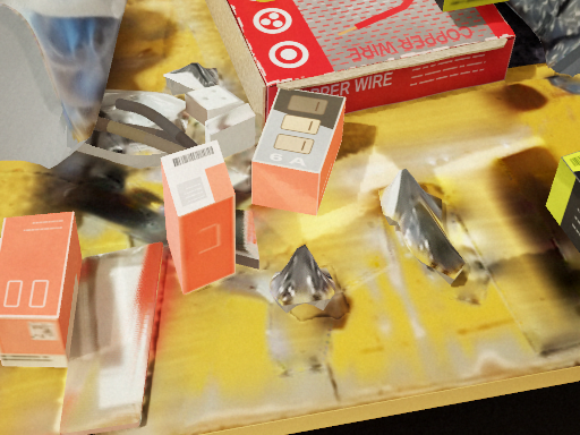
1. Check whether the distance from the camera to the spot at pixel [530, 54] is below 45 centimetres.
No.
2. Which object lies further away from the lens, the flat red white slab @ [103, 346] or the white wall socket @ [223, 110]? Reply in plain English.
As for the flat red white slab @ [103, 346] and the white wall socket @ [223, 110], the farther away is the white wall socket.
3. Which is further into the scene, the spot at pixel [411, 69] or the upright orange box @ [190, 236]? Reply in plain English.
From the camera's viewpoint, the farther of the spot at pixel [411, 69] and the upright orange box @ [190, 236] is the spot at pixel [411, 69].
